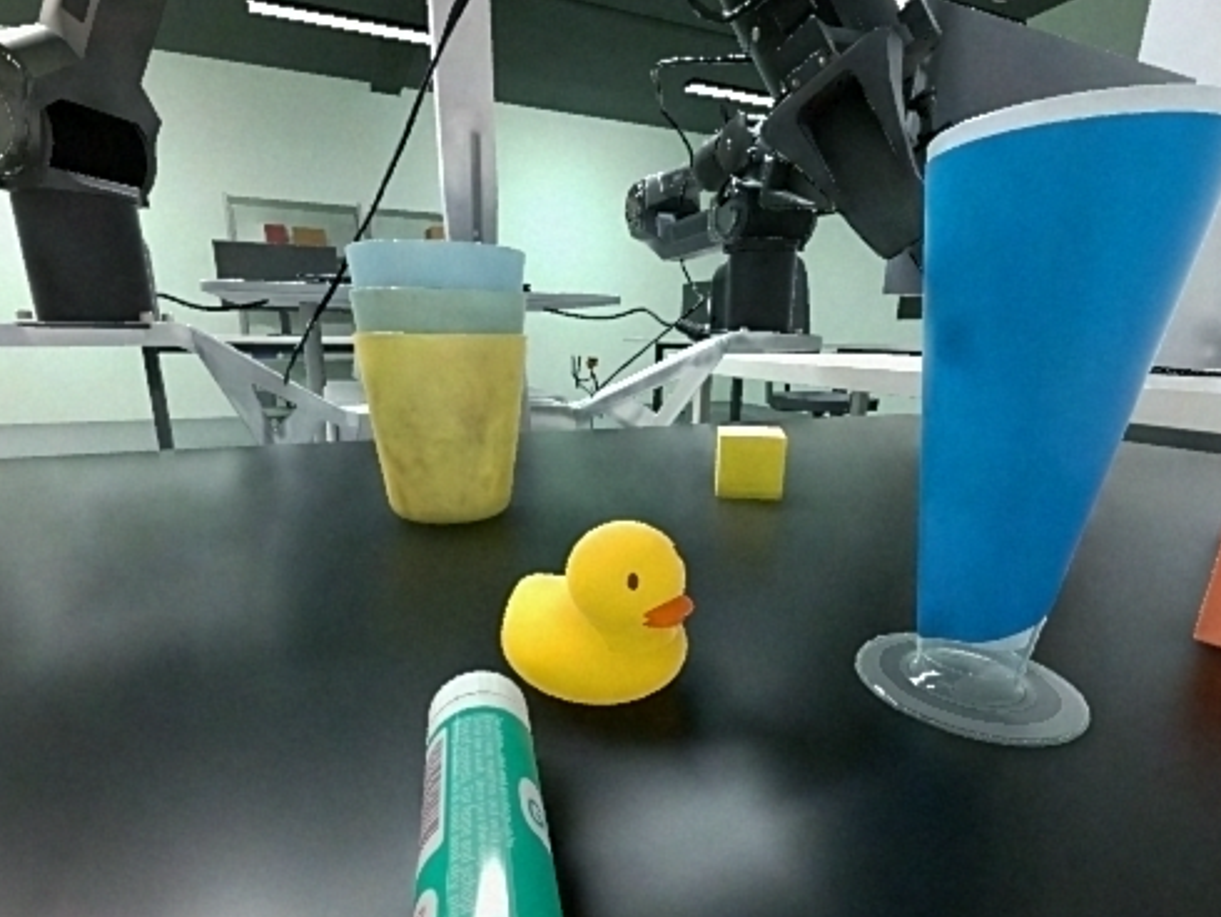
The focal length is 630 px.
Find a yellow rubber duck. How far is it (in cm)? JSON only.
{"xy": [641, 604], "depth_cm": 13.4}
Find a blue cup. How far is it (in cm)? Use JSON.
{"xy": [1095, 267], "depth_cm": 11.3}
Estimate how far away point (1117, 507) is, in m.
0.334
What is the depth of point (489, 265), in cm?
25.4
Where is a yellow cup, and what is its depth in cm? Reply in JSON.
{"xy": [444, 382], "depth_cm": 25.8}
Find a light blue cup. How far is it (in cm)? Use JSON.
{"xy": [479, 272], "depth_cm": 25.2}
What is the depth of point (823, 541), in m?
0.271
